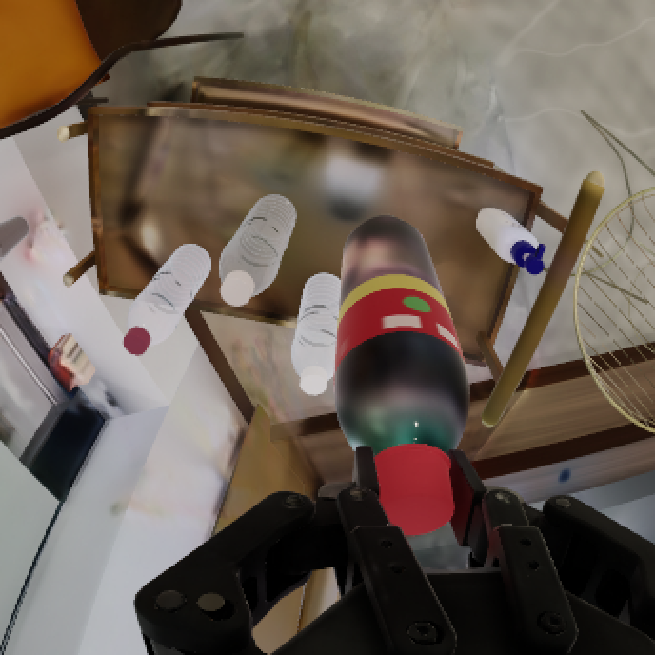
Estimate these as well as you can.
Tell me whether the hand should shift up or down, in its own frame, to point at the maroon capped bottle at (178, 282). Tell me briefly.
It's up.

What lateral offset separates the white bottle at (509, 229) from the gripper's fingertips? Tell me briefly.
Close to 173 mm to the right.

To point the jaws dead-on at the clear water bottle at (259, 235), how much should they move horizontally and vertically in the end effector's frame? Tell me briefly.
Go 112 mm to the left and 114 mm up.

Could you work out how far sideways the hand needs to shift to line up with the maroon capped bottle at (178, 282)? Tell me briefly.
Probably 235 mm to the left.

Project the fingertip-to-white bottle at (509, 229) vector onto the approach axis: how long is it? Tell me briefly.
Roughly 352 mm.

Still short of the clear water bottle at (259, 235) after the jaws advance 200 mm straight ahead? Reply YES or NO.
YES

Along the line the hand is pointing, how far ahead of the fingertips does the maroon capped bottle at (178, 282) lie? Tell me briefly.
378 mm along the approach axis.

